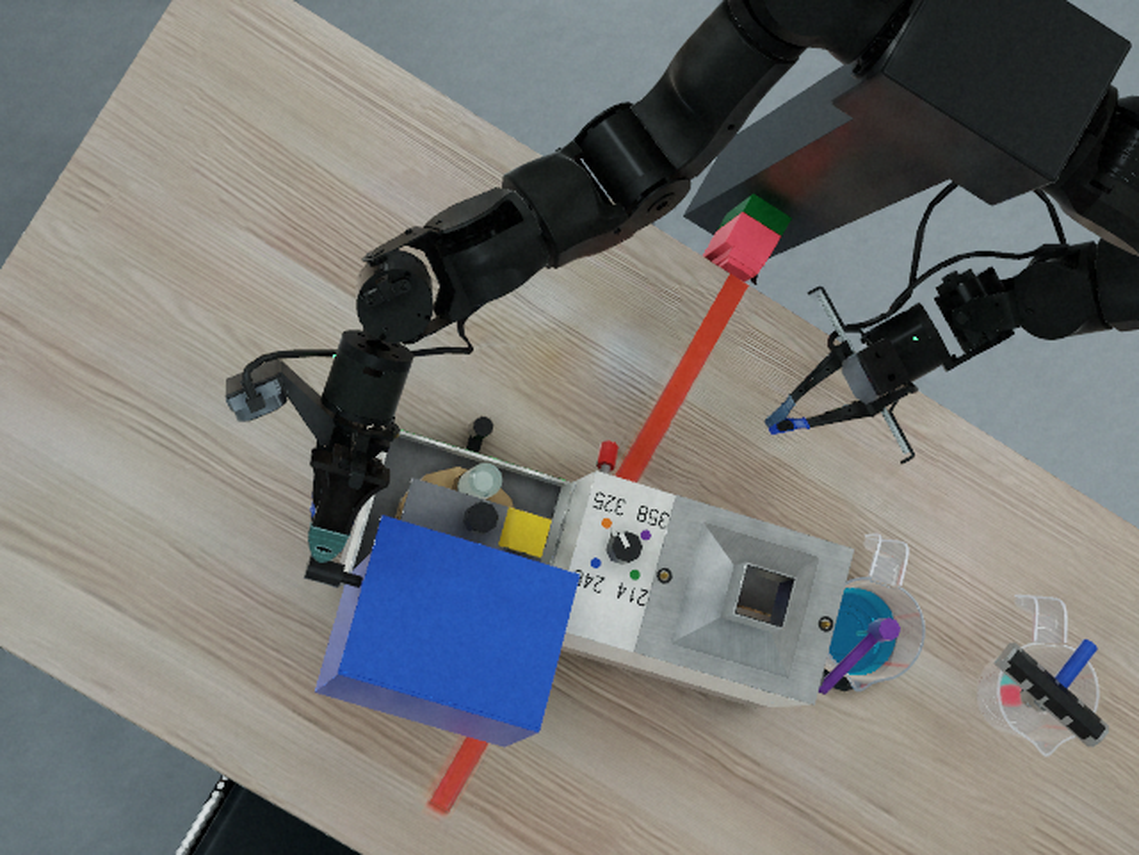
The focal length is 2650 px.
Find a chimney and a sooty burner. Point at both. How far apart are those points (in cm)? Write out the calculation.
Chimney: at (705, 538), depth ≈ 216.9 cm
Sooty burner: at (1056, 699), depth ≈ 228.3 cm
Gap in the image plane ≈ 34.0 cm
Depth gap = 228.3 - 216.9 = 11.4 cm
Straight-line distance = sqrt(gap in the image plane^2 + depth gap^2) = sqrt(34.0^2 + 11.4^2) = 35.9 cm
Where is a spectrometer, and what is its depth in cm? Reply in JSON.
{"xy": [444, 581], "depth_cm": 206.2}
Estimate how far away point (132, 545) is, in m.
2.25
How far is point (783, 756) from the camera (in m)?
2.34
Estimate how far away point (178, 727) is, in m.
2.24
